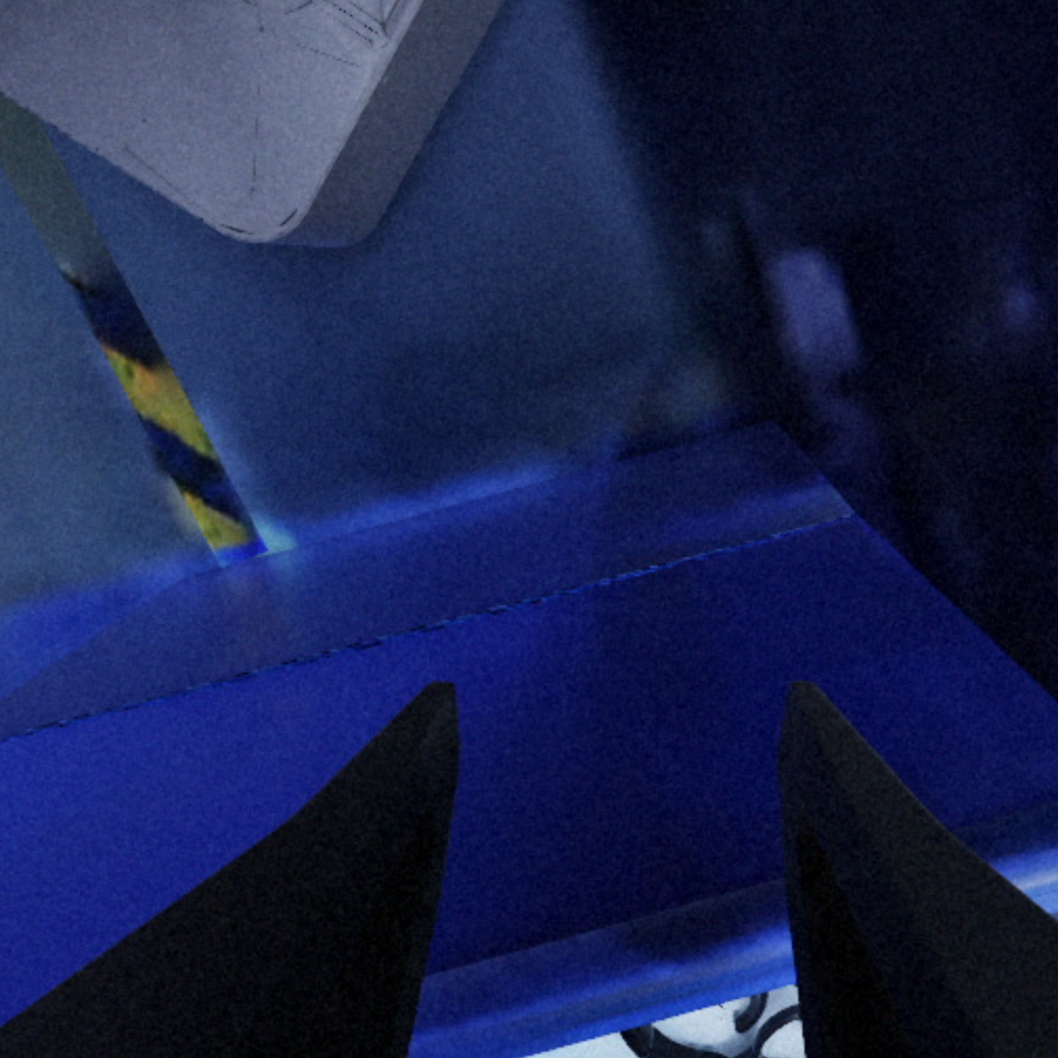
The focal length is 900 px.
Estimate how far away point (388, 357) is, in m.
0.956
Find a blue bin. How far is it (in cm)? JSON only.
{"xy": [702, 501], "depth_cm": 72.7}
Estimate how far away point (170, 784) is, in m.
0.476
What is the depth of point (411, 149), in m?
0.832
